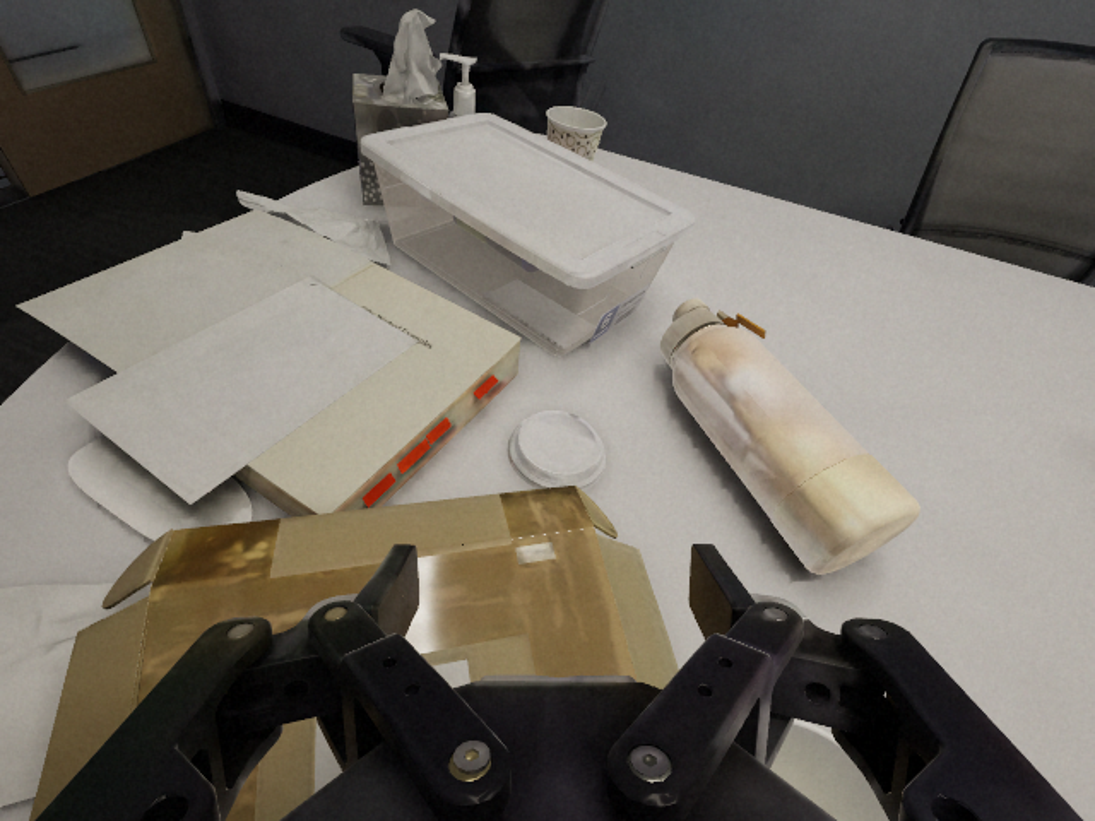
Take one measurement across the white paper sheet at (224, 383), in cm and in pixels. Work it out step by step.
Actual size ≈ 21.3 cm
Opposite edges: (127, 453), (344, 297)
Apparent size = sqrt((344 - 127)^2 + (453 - 297)^2) = 267 px
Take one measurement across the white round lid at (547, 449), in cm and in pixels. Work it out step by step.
Actual size ≈ 8.8 cm
Opposite edges: (506, 448), (605, 451)
Apparent size = sqrt((605 - 506)^2 + (451 - 448)^2) = 99 px
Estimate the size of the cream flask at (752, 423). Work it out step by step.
Actual size ≈ 23.2 cm
Opposite edges: (675, 345), (876, 549)
Apparent size = sqrt((876 - 675)^2 + (549 - 345)^2) = 286 px
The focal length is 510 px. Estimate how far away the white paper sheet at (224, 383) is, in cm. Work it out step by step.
Depth = focal length * actual size / apparent size = 510 * 21.3 / 267 = 40.7 cm
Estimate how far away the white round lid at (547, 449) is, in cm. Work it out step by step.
Depth = focal length * actual size / apparent size = 510 * 8.8 / 99 = 45.3 cm
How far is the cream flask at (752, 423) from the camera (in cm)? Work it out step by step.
Depth = focal length * actual size / apparent size = 510 * 23.2 / 286 = 41.4 cm
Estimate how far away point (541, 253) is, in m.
0.46
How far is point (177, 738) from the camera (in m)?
0.08
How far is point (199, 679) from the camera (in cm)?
9.6
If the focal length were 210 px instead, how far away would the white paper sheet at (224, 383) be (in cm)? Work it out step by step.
Depth = focal length * actual size / apparent size = 210 * 21.3 / 267 = 16.8 cm
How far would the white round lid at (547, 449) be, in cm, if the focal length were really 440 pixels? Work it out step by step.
Depth = focal length * actual size / apparent size = 440 * 8.8 / 99 = 39.1 cm
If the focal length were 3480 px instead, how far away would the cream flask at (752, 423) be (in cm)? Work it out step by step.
Depth = focal length * actual size / apparent size = 3480 * 23.2 / 286 = 282.3 cm
